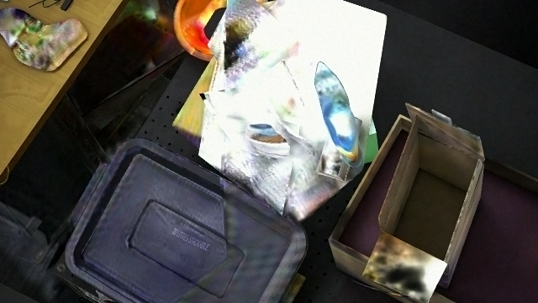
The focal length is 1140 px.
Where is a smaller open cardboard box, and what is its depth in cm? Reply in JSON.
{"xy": [435, 173], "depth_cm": 178.3}
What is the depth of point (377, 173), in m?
1.810
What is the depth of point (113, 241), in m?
1.897
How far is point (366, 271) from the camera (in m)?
1.605
